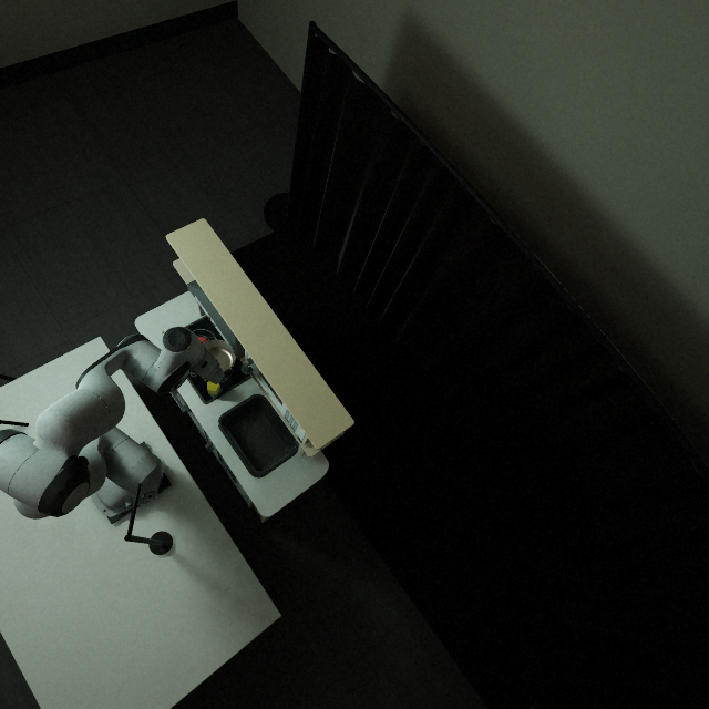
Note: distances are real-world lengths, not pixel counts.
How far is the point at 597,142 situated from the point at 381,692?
213.8cm

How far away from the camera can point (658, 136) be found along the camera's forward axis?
5.054 ft

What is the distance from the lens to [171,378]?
1.282 meters

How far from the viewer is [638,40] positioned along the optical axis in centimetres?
145.0

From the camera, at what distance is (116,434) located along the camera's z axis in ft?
4.281

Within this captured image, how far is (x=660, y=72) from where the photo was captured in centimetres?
144.8

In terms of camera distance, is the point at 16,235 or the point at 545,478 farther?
the point at 16,235

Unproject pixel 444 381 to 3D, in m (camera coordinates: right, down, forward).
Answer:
(0.425, 0.128, 2.385)

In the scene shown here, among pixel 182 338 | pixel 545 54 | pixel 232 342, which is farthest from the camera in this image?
pixel 545 54

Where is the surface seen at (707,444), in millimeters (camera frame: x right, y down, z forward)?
(1378, 353, 1978)

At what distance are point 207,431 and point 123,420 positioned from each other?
311mm

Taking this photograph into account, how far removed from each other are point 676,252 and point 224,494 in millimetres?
1888

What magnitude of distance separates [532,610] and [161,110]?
305.1cm

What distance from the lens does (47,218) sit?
2.368 m

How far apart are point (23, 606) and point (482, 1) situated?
2.422 meters

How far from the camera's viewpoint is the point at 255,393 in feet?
5.549

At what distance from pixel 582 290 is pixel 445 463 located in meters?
0.946

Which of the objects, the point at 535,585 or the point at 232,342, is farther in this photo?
the point at 535,585

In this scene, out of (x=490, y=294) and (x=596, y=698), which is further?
(x=596, y=698)

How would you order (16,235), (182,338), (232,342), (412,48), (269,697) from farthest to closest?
(16,235) > (412,48) > (269,697) > (232,342) > (182,338)

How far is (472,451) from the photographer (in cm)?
235.3

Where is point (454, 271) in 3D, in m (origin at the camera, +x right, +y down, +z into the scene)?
(0.360, -0.296, 1.816)

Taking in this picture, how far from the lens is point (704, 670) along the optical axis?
149.6cm
